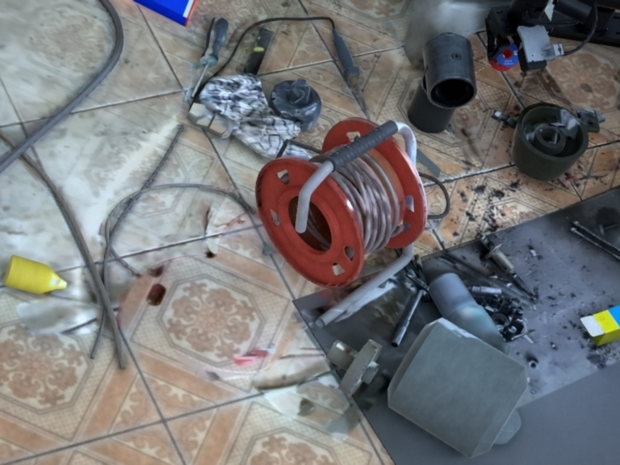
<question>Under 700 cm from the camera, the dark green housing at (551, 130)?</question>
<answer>Yes.</answer>
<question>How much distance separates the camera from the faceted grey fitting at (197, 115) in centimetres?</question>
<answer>It's 362 cm away.</answer>
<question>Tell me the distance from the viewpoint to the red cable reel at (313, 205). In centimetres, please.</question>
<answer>349 cm, roughly.</answer>
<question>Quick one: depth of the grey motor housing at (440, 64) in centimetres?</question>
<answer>It's roughly 366 cm from the lens.</answer>
